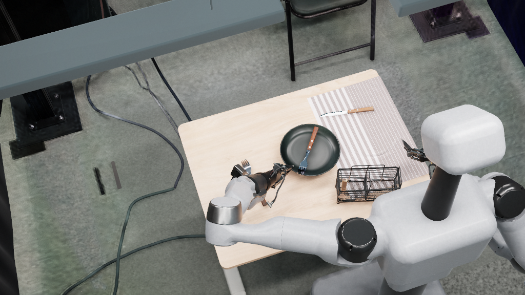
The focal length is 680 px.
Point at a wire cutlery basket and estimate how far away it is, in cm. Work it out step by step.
Position in the image: (395, 187)
Edges: (335, 185), (401, 181)
Size in pixels = √((401 - 335)² + (185 - 181)²) = 66 px
True size ≈ 23.3 cm
Distance = focal length × true size / size in pixels = 680 × 23.3 / 66 = 240.1 cm
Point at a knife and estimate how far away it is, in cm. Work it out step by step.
Position in the image: (332, 114)
Edges: (321, 115), (373, 108)
Size in pixels = √((373 - 321)² + (115 - 108)²) = 52 px
True size ≈ 19.6 cm
Distance = focal length × true size / size in pixels = 680 × 19.6 / 52 = 256.3 cm
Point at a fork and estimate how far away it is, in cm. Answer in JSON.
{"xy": [310, 145], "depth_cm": 238.7}
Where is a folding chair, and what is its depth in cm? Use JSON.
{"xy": [308, 12], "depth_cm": 302.2}
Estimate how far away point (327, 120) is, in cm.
252.2
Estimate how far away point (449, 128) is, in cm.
142.9
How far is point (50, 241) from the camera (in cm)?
296.2
